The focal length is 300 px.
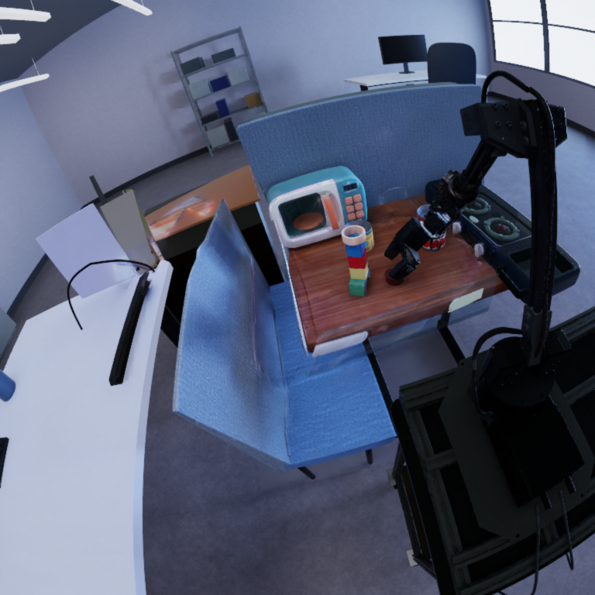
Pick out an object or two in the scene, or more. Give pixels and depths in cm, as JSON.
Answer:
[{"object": "teal toy microwave", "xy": [338, 196], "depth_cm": 66.5}, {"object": "ring", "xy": [362, 232], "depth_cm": 50.9}]

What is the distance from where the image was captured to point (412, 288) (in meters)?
0.57

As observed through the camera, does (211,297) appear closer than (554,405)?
No

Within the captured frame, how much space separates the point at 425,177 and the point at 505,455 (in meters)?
0.74

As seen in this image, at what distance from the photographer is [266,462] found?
0.59 metres

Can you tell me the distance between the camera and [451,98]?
0.61 meters

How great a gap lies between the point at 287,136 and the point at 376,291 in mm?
414

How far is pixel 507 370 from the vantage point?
0.26 metres

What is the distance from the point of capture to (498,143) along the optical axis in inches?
7.90

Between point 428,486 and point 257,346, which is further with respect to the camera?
point 257,346

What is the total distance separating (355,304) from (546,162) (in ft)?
1.41

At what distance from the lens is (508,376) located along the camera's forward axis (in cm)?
26.7

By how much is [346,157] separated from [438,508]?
0.75 m

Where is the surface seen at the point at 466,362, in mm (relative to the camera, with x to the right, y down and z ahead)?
(258, 99, 408)

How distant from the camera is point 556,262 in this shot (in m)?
0.49

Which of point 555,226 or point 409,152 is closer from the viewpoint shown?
point 555,226

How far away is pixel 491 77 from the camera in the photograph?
0.21 meters

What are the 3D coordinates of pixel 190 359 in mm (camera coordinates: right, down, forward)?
(-176, 101, 468)
